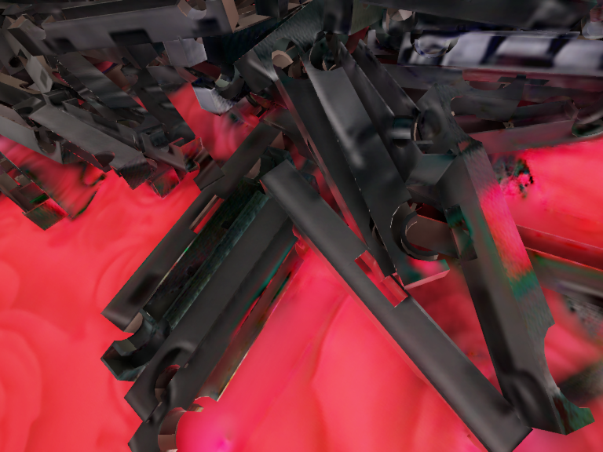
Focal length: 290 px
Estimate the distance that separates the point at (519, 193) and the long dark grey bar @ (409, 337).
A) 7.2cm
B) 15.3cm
B
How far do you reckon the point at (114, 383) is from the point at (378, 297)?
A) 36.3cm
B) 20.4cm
B
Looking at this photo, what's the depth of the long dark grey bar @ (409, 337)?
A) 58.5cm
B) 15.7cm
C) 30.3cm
B
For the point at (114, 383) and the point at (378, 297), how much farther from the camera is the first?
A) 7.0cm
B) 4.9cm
B
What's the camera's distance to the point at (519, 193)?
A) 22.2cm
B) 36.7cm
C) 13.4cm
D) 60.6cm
A
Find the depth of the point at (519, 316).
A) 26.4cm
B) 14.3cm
B
